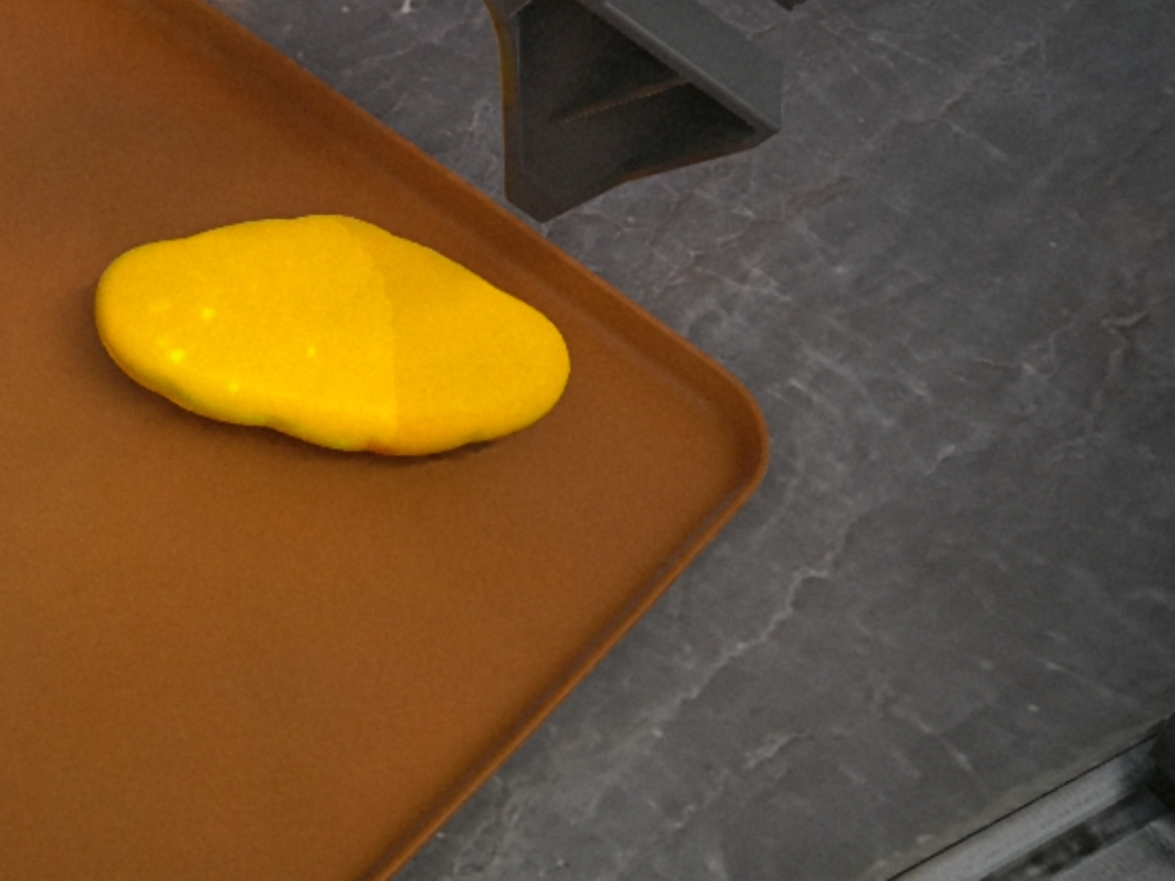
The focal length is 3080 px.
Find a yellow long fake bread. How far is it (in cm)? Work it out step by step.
Location: (316, 313)
Opposite edges: (104, 273), (563, 388)
Span in the image = sqrt((563 - 104)**2 + (388 - 273)**2) = 473 px
Real span ~ 12.4 cm
Depth = focal length * real span / span in the image = 3080 * 12.4 / 473 = 80.7 cm
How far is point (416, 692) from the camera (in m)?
0.775
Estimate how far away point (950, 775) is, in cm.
78.6
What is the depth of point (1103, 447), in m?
0.866
